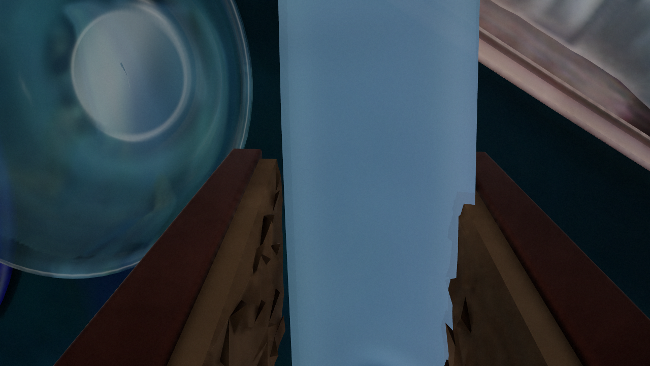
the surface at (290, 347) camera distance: 9.2 in.
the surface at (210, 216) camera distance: 1.9 in.
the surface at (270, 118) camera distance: 8.3 in.
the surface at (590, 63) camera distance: 7.5 in.
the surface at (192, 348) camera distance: 1.3 in.
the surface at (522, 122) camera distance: 7.9 in.
